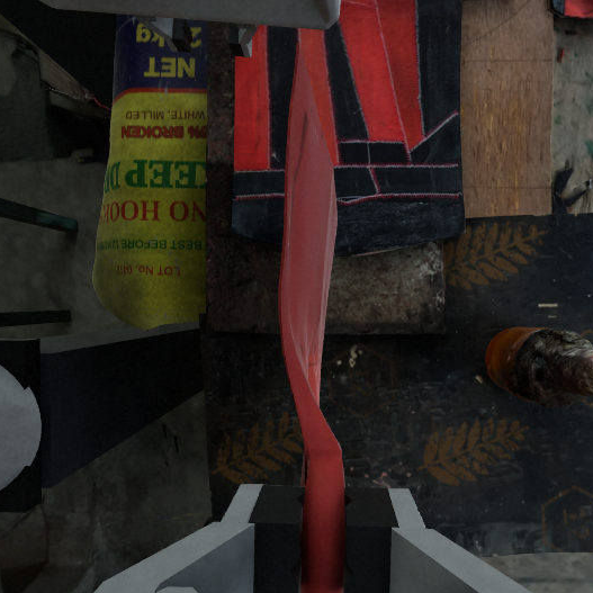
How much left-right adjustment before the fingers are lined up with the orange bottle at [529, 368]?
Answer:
14.9 centimeters right
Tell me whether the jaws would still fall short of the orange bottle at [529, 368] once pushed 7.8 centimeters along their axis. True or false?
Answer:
true
